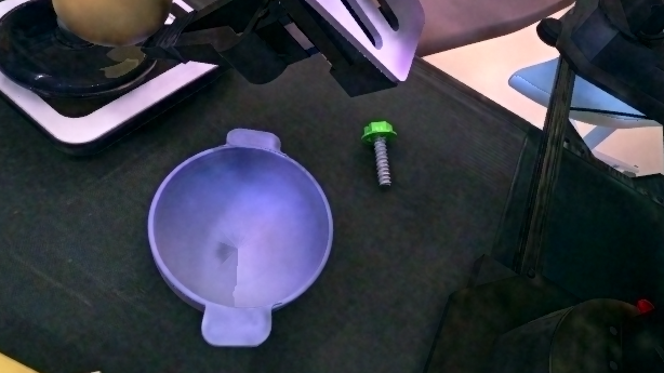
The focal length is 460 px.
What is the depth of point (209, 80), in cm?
41.9
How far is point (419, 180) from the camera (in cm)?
45.2
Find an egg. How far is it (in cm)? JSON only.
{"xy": [96, 7], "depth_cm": 18.3}
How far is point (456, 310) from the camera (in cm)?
34.6
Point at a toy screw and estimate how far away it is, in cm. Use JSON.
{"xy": [375, 132], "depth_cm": 43.0}
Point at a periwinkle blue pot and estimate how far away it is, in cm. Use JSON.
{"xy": [239, 249], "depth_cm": 34.9}
